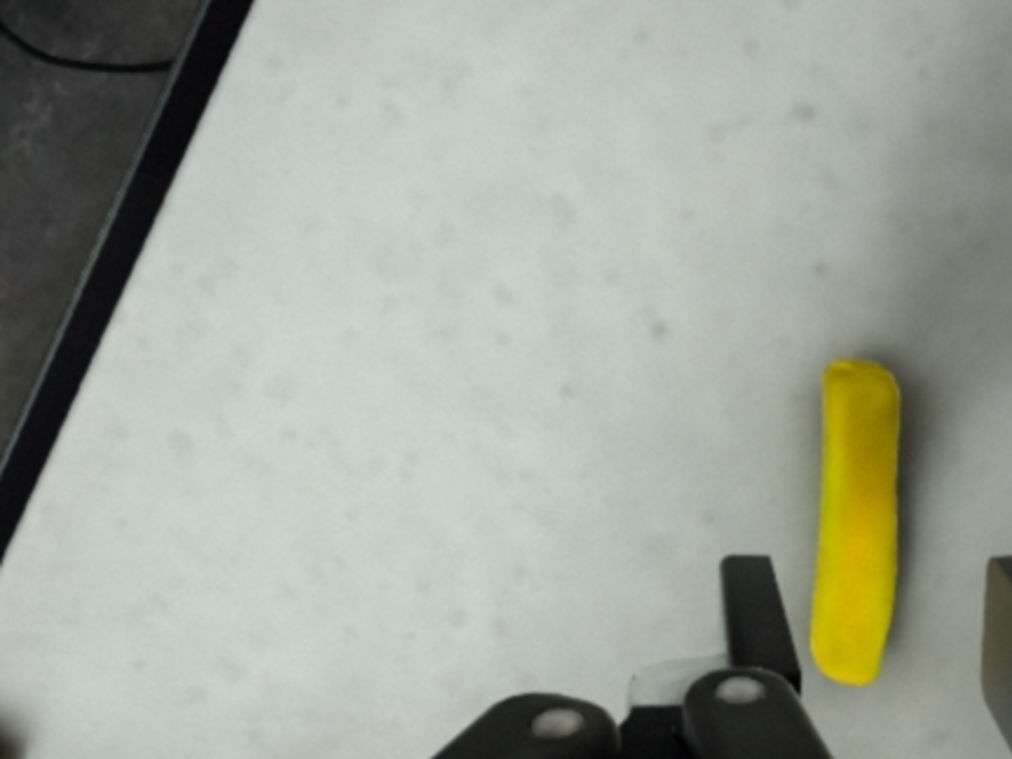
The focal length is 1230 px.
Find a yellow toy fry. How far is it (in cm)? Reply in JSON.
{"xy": [846, 525], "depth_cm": 20.4}
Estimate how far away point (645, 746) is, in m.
0.125
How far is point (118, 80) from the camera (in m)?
1.038
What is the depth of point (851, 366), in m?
0.200
